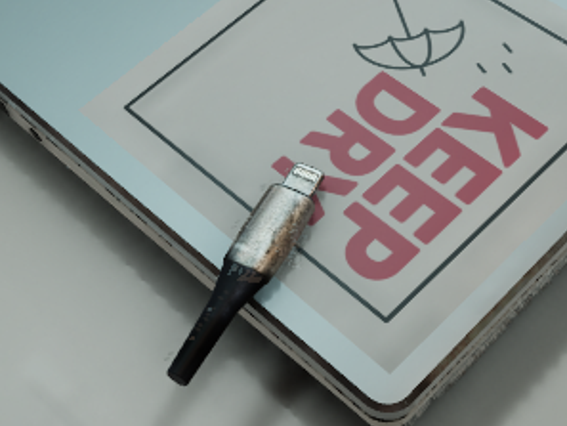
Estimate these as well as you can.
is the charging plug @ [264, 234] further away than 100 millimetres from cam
Yes.

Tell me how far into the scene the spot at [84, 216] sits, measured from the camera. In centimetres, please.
24.2

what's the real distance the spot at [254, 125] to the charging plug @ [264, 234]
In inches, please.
1.2

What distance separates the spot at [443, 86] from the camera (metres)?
0.227

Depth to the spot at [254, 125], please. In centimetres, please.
22.5

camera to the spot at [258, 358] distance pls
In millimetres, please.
220

